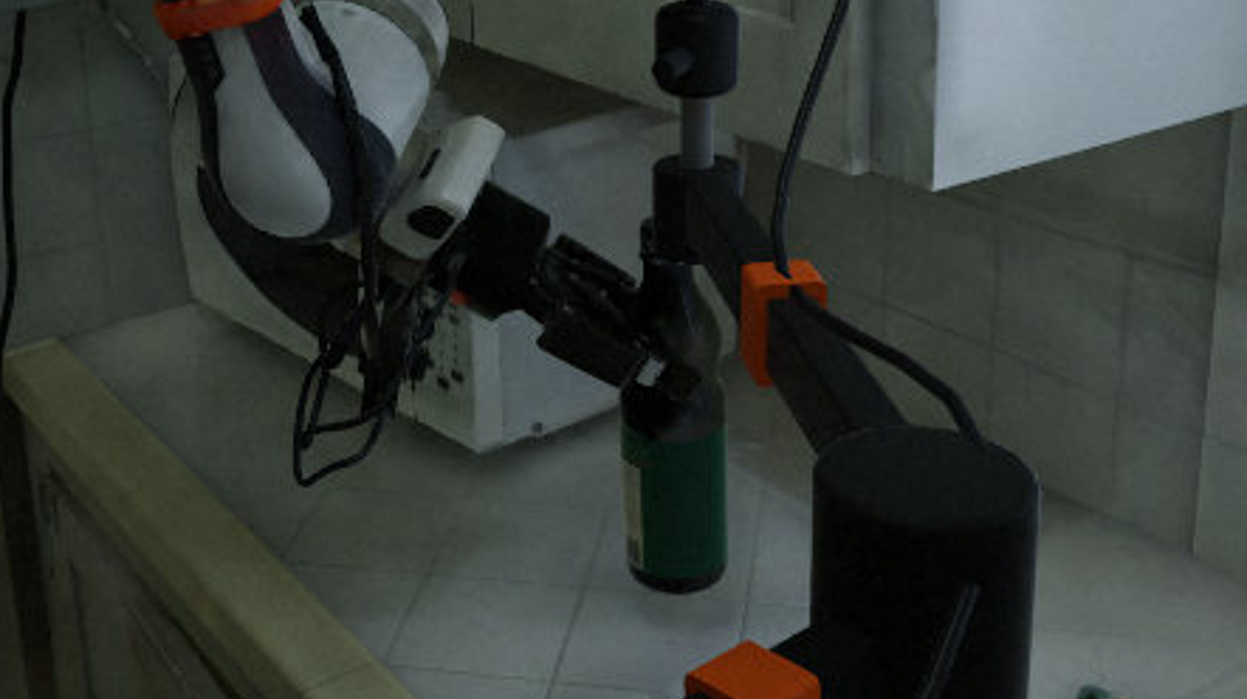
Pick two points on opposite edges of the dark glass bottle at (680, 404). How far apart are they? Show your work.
True size ≈ 6.5 cm
Opposite edges: (618, 407), (724, 403)
Size in pixels = sqrt((724 - 618)^2 + (407 - 403)^2) = 106 px
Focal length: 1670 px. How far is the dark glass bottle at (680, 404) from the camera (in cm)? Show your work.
Distance = focal length * true size / size in pixels = 1670 * 6.5 / 106 = 102.4 cm
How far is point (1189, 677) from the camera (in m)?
1.001
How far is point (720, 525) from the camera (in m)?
1.041
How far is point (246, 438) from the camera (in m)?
1.365
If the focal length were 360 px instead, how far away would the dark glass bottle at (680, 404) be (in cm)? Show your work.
Distance = focal length * true size / size in pixels = 360 * 6.5 / 106 = 22.1 cm
